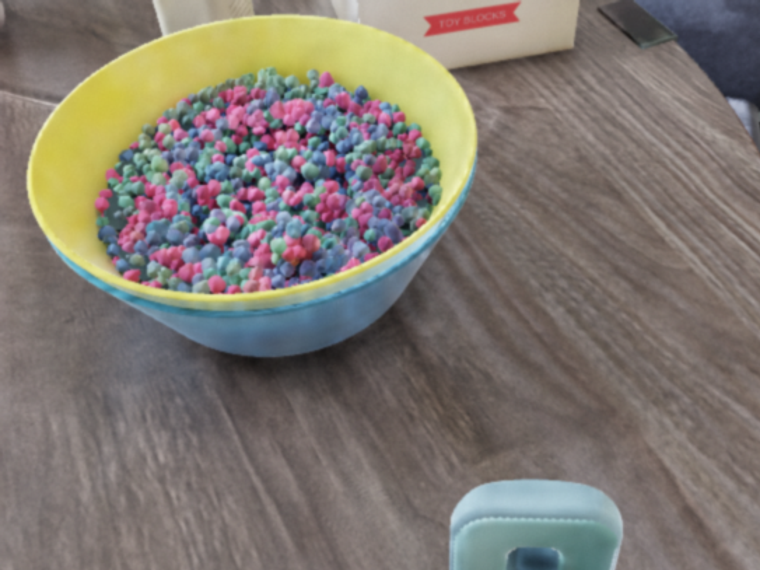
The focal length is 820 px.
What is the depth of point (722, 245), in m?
0.393
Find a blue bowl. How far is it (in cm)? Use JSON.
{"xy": [319, 331], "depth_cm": 31.5}
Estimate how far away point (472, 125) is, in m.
0.329
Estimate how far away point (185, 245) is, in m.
0.322
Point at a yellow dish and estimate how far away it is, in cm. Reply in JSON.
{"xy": [186, 65], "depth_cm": 37.6}
